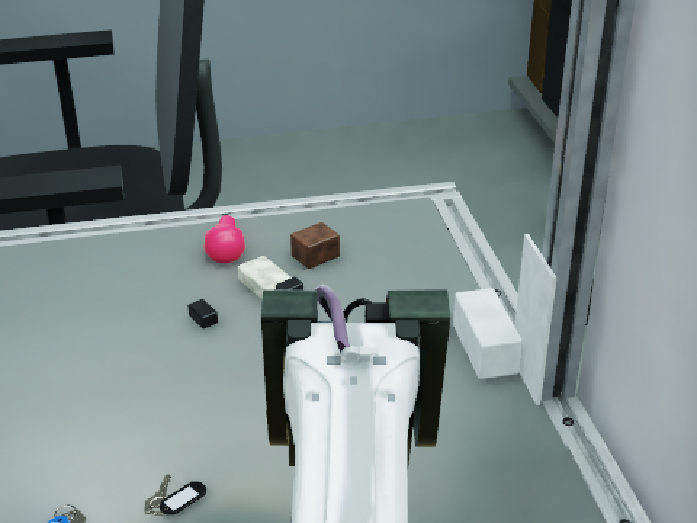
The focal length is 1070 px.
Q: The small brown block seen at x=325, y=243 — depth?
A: 132.9 centimeters.
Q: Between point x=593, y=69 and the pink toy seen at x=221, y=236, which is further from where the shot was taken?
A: The pink toy seen at x=221, y=236.
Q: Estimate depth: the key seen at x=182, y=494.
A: 101.5 centimeters.
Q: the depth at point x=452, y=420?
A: 110.7 centimeters.
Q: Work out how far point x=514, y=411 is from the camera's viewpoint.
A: 111.8 centimeters.
